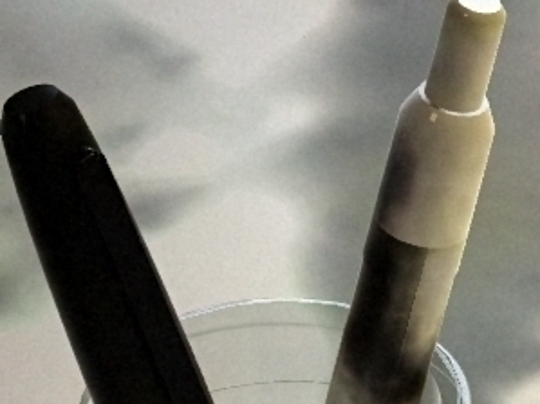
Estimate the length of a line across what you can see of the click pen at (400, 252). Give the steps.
True span ≈ 1.0 cm
Endpoints: (364, 243), (458, 267)
Span in pixels = √((458 - 364)² + (267 - 243)²) = 97 px
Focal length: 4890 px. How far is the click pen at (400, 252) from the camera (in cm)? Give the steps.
Depth = focal length · true span / span in pixels = 4890 · 1.0 / 97 = 50.4 cm
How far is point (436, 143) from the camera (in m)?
0.518
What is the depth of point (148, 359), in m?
0.521
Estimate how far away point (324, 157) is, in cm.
75.7
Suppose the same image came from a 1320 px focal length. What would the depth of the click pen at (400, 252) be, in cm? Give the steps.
Depth = focal length · true span / span in pixels = 1320 · 1.0 / 97 = 13.6 cm
